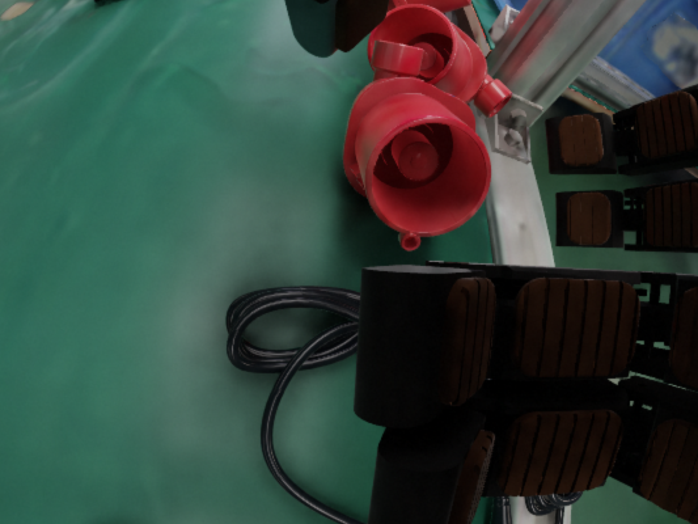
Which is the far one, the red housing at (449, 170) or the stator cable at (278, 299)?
The red housing

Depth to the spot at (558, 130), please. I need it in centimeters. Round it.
11 centimeters

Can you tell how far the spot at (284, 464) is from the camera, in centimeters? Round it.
12 centimeters

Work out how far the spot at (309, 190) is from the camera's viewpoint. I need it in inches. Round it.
7 inches

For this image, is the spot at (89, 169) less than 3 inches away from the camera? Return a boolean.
False

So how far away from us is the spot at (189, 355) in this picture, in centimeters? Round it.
13 centimeters

